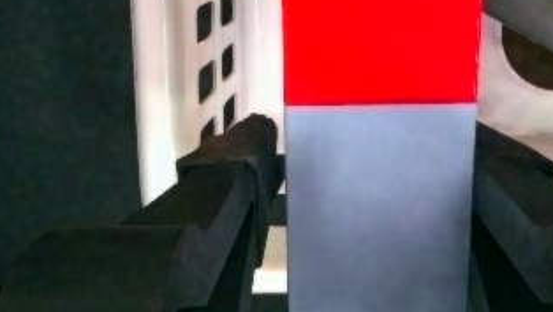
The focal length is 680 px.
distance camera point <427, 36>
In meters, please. 0.111
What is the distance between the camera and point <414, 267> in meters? 0.126
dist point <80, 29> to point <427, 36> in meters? 0.276
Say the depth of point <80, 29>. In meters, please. 0.353
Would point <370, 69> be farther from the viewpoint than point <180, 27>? No.
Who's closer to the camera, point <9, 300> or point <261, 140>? point <9, 300>
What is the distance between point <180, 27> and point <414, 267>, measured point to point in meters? 0.147
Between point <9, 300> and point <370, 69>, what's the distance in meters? 0.064
